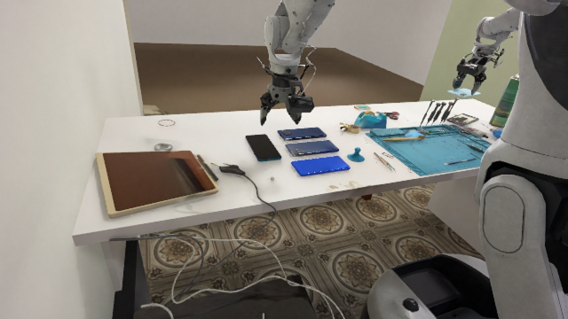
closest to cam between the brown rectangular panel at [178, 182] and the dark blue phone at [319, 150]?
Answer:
brown rectangular panel
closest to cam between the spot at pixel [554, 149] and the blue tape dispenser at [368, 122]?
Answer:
spot at pixel [554, 149]
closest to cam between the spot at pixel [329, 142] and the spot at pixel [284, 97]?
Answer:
spot at pixel [284, 97]
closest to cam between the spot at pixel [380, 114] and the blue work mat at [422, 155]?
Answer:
blue work mat at [422, 155]
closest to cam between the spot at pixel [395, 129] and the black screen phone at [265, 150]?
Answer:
black screen phone at [265, 150]
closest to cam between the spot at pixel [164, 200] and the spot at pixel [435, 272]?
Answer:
spot at pixel [164, 200]
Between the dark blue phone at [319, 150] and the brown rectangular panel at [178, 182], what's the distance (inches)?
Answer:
17.3
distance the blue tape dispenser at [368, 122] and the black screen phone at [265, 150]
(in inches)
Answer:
17.9
